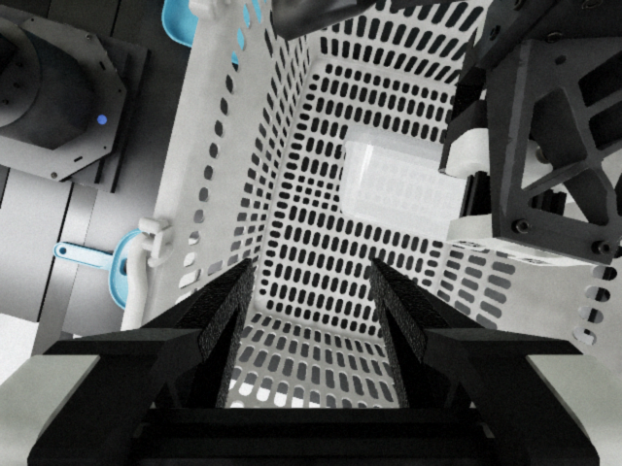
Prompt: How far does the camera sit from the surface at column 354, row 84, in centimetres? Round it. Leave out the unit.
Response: 40

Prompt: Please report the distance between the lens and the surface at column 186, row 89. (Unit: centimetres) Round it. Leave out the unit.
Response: 17

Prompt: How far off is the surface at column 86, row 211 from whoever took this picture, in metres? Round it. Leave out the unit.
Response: 0.41

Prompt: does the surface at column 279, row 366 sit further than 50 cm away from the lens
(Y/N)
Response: N

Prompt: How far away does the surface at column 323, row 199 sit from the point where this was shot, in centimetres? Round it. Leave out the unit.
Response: 41

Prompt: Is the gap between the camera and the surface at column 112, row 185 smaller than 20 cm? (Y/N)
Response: N

